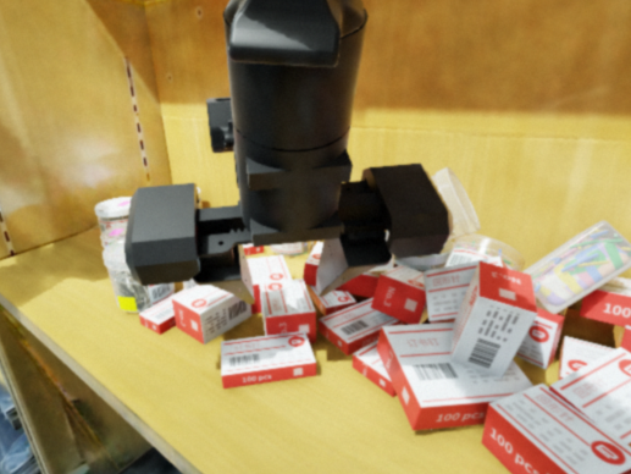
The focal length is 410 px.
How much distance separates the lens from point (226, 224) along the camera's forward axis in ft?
0.775

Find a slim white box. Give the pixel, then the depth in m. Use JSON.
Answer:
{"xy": [288, 359], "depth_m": 0.279}

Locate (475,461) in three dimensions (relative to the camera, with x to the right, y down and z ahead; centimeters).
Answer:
(8.3, 11.8, 22.5)

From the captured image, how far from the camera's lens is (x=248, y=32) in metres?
0.128

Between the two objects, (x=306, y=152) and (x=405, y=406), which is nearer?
(x=306, y=152)

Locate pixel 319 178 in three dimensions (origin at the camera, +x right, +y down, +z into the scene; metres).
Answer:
(0.001, -0.027, 0.193)

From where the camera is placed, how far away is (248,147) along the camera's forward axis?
18.5cm

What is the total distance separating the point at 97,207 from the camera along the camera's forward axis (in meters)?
0.504

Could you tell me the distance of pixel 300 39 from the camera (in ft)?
0.419

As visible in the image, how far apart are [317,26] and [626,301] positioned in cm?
26.9

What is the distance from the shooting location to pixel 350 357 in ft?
0.987

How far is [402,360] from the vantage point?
251mm

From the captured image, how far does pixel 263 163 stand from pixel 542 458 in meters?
0.187

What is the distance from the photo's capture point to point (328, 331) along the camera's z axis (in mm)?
315

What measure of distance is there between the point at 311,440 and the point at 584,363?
7.11 inches

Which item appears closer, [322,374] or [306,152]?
[306,152]

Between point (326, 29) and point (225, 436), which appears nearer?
point (326, 29)

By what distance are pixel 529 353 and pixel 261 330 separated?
0.630ft
